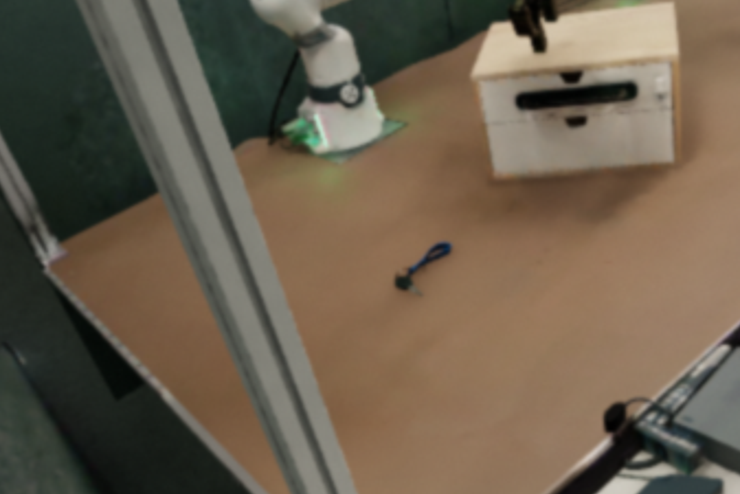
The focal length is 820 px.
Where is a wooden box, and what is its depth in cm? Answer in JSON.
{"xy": [561, 97], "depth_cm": 140.1}
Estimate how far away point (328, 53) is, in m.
1.646
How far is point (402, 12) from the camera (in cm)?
203.7
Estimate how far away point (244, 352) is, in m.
0.564
